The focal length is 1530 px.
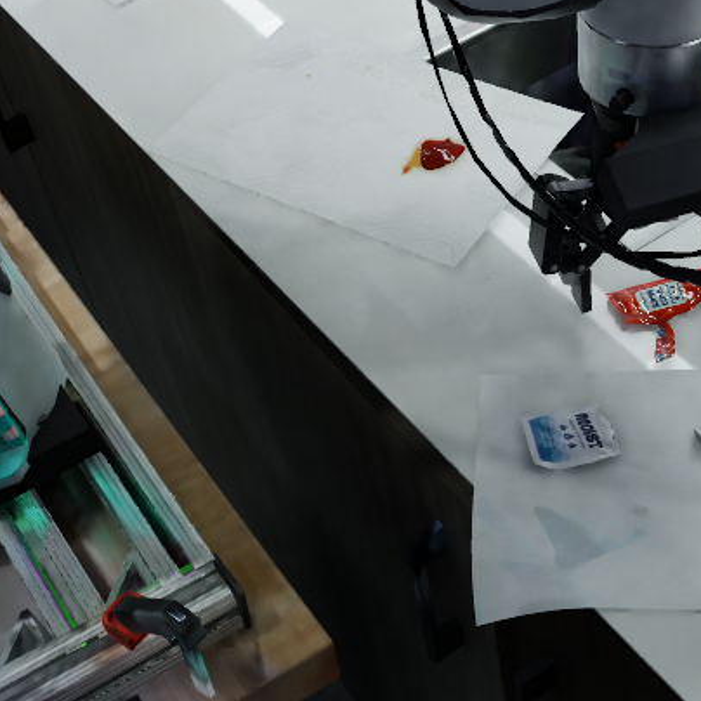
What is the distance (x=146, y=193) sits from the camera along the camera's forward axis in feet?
4.30

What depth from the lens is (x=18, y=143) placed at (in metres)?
1.58

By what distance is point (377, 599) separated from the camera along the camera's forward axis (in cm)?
132.4

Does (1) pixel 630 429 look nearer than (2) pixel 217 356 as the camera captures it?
Yes

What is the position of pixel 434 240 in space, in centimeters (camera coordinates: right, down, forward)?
(5.9, -7.7, 107.4)

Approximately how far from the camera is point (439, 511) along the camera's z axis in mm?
1015

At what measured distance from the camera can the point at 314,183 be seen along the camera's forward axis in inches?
44.61

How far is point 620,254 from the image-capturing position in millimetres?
887

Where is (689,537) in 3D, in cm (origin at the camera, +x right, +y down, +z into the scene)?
(19.7, 10.8, 87.2)

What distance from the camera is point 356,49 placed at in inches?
48.47

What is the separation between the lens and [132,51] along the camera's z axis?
4.190ft

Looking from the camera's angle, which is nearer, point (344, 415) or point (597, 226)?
point (597, 226)

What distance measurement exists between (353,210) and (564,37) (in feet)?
0.98

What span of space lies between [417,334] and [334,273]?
3.39 inches

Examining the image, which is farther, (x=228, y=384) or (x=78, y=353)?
(x=228, y=384)

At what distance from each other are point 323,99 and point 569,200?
344mm

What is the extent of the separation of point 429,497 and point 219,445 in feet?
2.04
